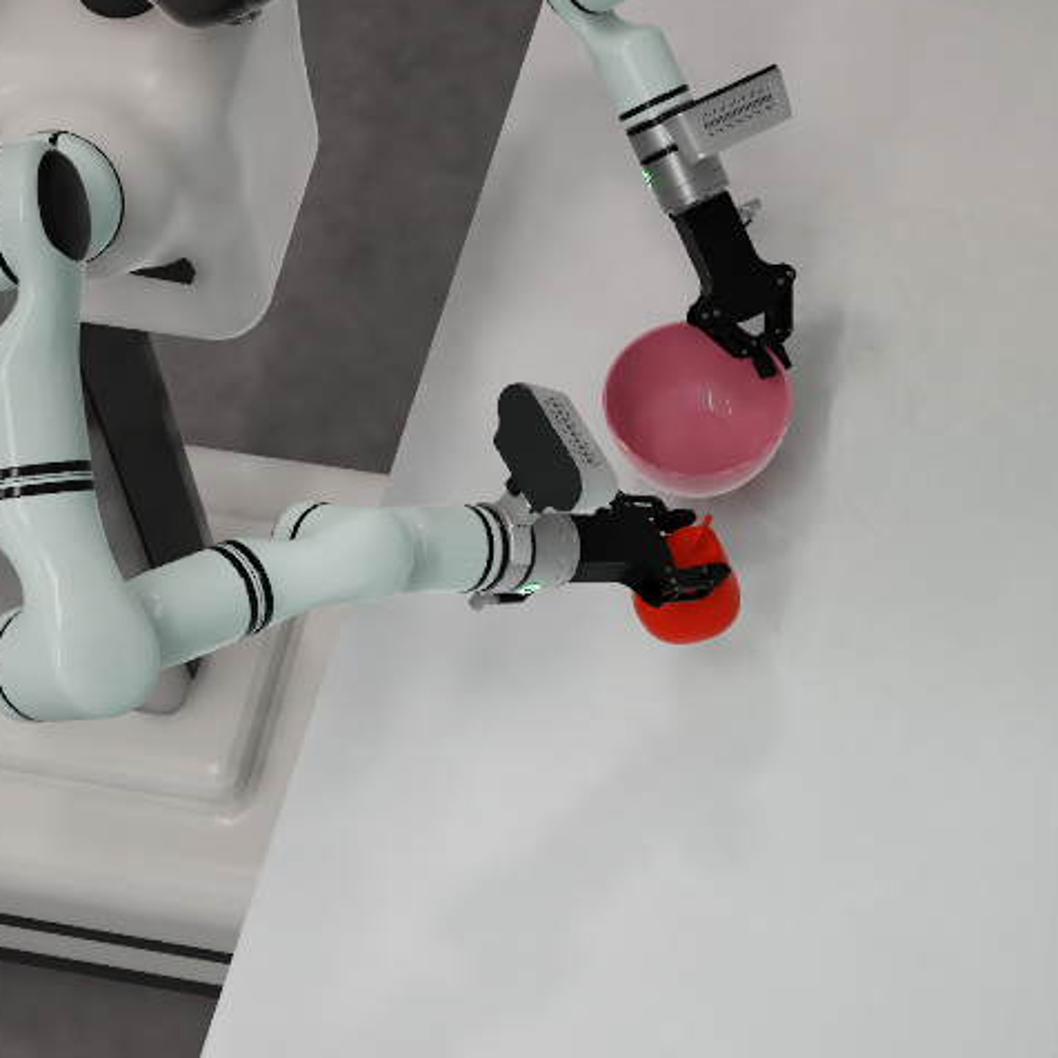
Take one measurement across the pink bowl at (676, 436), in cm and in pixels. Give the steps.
Actual size ≈ 14.4 cm
Edge pixels: (604, 386), (782, 436)
Size in pixels = sqrt((782 - 604)^2 + (436 - 386)^2) = 185 px
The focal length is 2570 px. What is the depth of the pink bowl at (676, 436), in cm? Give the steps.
Distance from the camera = focal length * actual size / size in pixels = 2570 * 14.4 / 185 = 200.0 cm
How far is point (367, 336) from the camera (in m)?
3.04
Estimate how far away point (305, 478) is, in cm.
256.7
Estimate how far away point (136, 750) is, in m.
2.38
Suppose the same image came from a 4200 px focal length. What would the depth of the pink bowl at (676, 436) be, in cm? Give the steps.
Distance from the camera = focal length * actual size / size in pixels = 4200 * 14.4 / 185 = 326.9 cm
